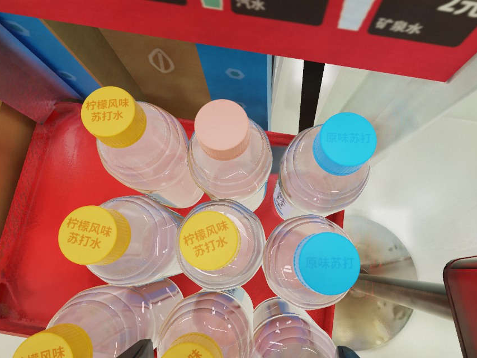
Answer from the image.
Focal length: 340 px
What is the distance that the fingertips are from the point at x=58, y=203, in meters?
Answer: About 0.354m
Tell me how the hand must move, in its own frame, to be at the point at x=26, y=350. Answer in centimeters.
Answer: 10.5cm left, 4.9cm down and 5.5cm forward
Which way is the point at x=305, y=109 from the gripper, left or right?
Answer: Right
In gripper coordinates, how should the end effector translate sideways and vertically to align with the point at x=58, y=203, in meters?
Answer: 0.218m left and 0.060m down
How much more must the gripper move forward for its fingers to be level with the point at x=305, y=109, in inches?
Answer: About 14.2in
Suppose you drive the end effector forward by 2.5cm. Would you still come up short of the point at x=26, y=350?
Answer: Yes
